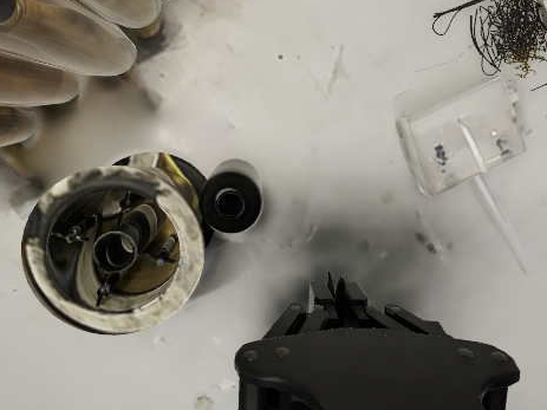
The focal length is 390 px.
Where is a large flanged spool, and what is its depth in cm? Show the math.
Position in the image: (109, 245)
Endpoints: (96, 166), (146, 328)
Span in the image = √((146 − 96)² + (328 − 166)²) = 170 px
Actual span ≈ 7.4 cm
Distance from the camera = focal length × actual span ÷ span in the image = 390 × 7.4 ÷ 170 = 17.0 cm
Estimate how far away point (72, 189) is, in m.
0.16
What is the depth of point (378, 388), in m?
0.11
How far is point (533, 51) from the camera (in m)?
0.23
